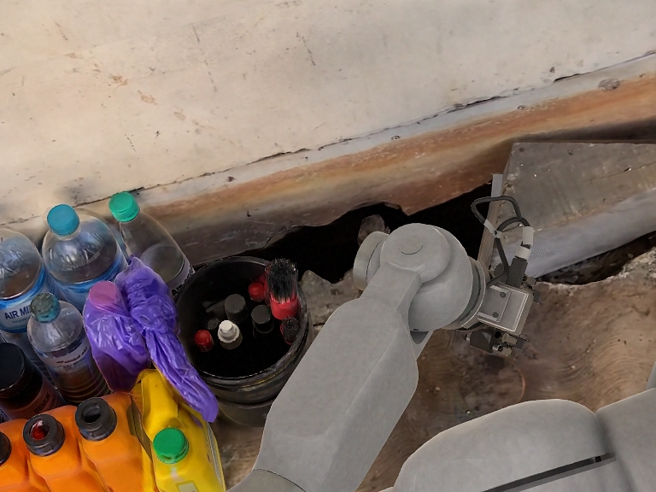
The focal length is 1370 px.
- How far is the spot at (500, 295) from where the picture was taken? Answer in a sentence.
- The distance between the lens and the spot at (500, 295) is 128 cm.
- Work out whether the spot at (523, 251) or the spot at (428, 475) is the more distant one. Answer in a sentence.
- Between the spot at (428, 475) and the spot at (523, 251), the one that lies farther from the camera is the spot at (523, 251).
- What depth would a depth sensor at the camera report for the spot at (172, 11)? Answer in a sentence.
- The spot at (172, 11) has a depth from the camera of 137 cm.
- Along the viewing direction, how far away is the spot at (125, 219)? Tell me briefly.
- The scene depth at the spot at (125, 219) is 160 cm.
